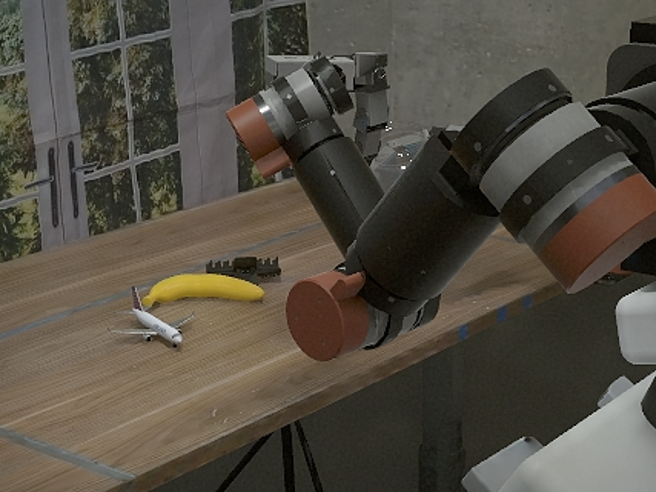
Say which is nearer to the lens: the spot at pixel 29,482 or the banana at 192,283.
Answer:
the spot at pixel 29,482
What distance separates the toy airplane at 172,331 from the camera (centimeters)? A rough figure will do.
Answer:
about 206 cm
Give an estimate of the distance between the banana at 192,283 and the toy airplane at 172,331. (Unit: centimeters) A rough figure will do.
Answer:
about 21 cm
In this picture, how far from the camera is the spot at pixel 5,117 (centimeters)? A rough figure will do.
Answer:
about 242 cm
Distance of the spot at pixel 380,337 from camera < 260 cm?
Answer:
yes
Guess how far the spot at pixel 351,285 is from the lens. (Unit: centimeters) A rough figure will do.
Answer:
about 159 cm
